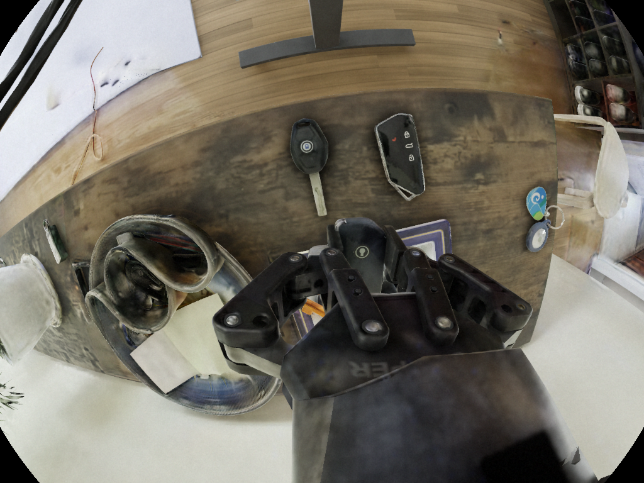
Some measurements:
(1) Give the 3D distance separating point (252, 25) and the black car key located at (312, 161). Round it. Write numbers in words.
Solution: one hundred two centimetres
(2) how far between point (404, 22) and the white paper located at (156, 358)
Round it. Write numbers in words.
Solution: one hundred twenty-eight centimetres
(3) Between point (590, 247) and point (249, 10), what's the distance? Round it. Write numbers in words.
Solution: two hundred thirty centimetres
(4) If you measured from the camera, would the white paper located at (156, 358) or the black car key located at (312, 161) be closer?
Solution: the black car key
(5) What is the distance between the camera and point (121, 215)? Round it. Write numbers in words.
Solution: twenty-four centimetres
(6) Is point (249, 10) or point (155, 378) the nearer one?
Solution: point (155, 378)
(7) How far away does point (252, 25) sit from the point where this was shot? Round it. Write numbers in words.
Solution: seventy-six centimetres
(8) Point (501, 16) from point (121, 215), distance? Round it. Write numbers in words.
Solution: one hundred fifty-eight centimetres
